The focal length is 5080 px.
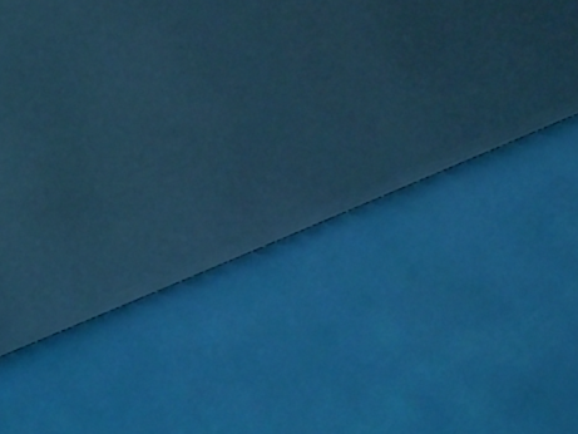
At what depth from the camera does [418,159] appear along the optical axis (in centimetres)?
138.8

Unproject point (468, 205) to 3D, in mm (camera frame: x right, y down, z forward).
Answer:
(49, -3, 1389)

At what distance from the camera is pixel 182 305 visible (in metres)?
1.39

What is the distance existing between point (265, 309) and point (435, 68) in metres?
0.08

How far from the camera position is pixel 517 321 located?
1383 mm

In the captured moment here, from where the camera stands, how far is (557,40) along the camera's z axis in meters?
1.39

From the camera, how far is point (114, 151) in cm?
139.5

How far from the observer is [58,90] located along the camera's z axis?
1.40 m

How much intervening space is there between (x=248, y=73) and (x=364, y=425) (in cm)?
10.2

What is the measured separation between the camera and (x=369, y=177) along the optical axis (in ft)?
4.56

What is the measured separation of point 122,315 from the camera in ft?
4.57

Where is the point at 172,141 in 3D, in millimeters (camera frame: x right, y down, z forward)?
(-32, -21, 1394)

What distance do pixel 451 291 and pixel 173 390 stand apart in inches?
3.18

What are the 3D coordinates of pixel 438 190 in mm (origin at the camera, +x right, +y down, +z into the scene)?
(41, -7, 1390)

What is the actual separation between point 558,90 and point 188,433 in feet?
0.45

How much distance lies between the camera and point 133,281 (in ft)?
4.56
